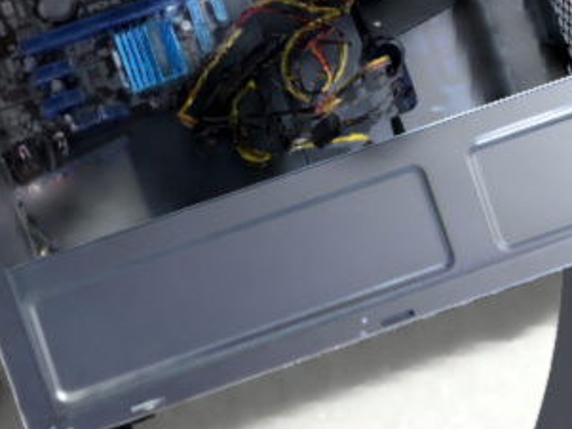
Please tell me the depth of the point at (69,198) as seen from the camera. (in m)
about 0.907 m
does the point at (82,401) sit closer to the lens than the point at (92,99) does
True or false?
true
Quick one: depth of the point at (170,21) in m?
about 0.898 m
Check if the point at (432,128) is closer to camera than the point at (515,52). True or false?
true
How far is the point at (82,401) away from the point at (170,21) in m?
about 0.278 m
